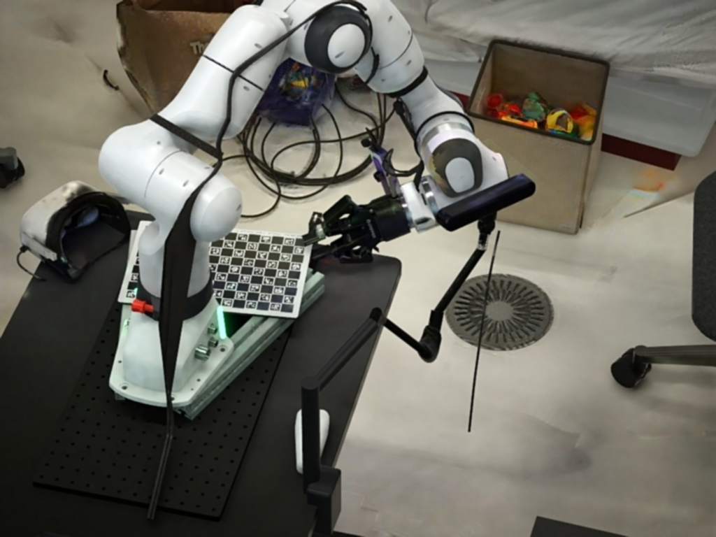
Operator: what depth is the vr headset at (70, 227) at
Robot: about 4.09m
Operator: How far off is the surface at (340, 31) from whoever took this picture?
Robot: about 3.60m
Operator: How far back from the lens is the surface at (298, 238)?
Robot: about 4.04m
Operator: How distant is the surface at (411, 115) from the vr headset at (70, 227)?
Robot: about 0.62m
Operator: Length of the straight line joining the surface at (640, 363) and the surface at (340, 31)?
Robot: about 1.48m
